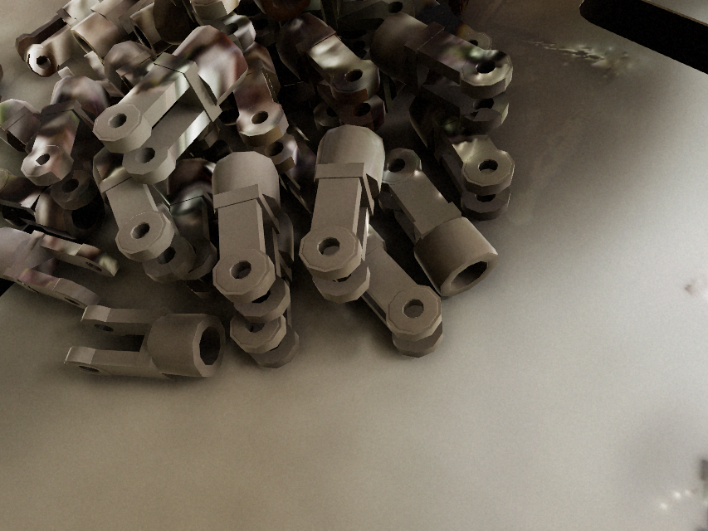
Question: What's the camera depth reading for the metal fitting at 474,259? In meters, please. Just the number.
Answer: 0.095

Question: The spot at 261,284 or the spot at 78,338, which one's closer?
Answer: spot at 261,284

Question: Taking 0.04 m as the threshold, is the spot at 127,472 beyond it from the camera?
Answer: Yes.

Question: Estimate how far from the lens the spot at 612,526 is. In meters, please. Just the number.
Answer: 0.082

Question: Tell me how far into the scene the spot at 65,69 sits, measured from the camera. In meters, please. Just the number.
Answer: 0.154

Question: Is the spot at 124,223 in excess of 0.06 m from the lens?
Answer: Yes.

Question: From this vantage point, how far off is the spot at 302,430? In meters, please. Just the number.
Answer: 0.097

